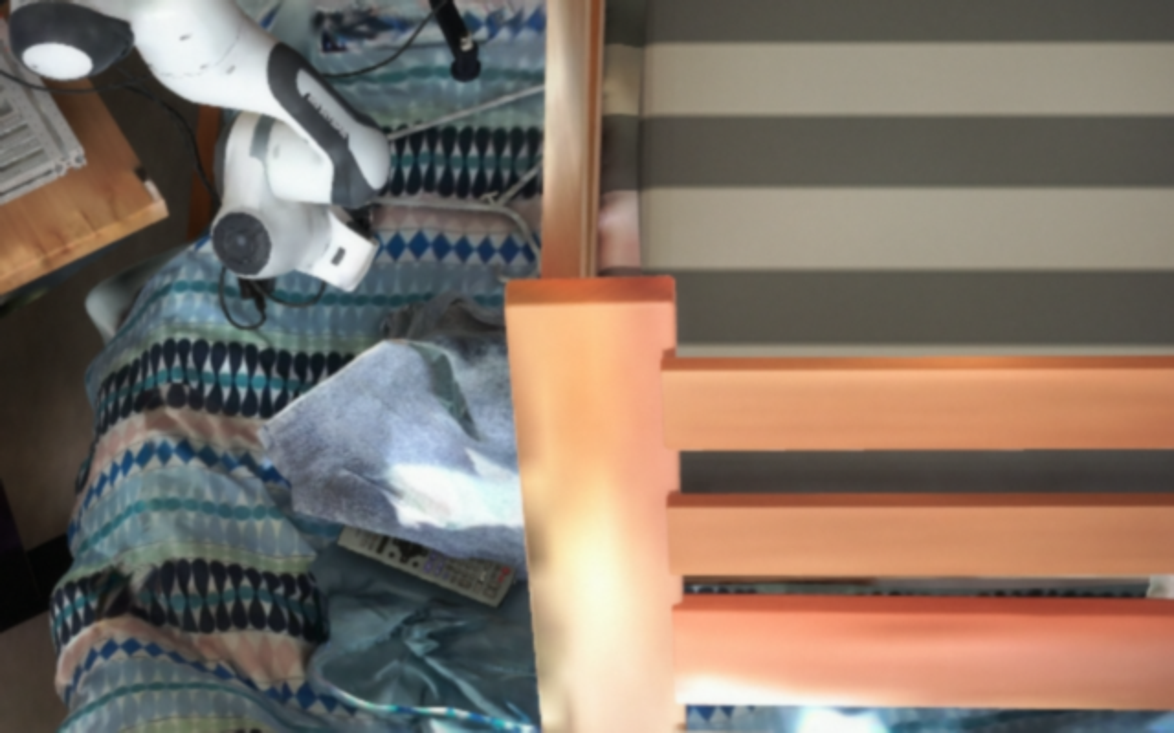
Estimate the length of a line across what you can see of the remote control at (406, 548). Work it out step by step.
True size ≈ 19.1 cm
Edges: (344, 524), (509, 590)
Size in pixels = √((509 − 344)² + (590 − 524)²) = 178 px
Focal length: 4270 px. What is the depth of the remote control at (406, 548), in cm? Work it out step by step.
Depth = focal length × true size ÷ size in pixels = 4270 × 19.1 ÷ 178 = 458.2 cm
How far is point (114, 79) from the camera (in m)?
5.69
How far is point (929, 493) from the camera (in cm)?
345.3
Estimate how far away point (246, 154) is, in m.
4.48
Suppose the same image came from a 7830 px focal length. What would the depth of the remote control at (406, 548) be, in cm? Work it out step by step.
Depth = focal length × true size ÷ size in pixels = 7830 × 19.1 ÷ 178 = 840.2 cm
